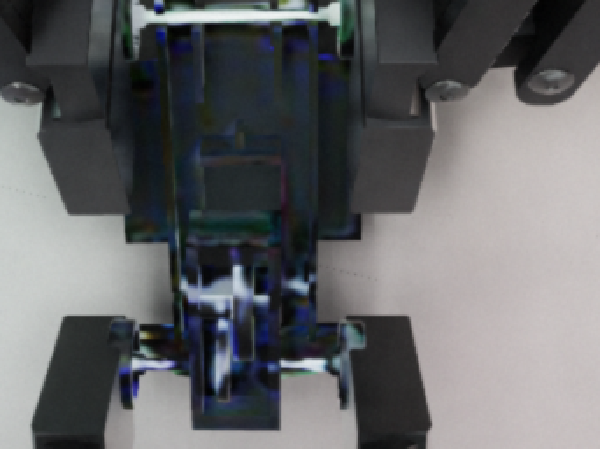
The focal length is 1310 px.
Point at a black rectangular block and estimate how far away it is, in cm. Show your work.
Location: (250, 346)
Edge pixels: (235, 210), (235, 429)
Apparent size = 429 - 210 = 219 px
Actual size ≈ 2.5 cm
Depth = focal length · actual size / apparent size = 1310 · 2.5 / 219 = 15.0 cm
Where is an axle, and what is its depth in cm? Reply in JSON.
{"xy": [344, 32], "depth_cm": 14.5}
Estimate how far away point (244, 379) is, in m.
0.147
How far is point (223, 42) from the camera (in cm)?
15.2
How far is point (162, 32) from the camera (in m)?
0.148
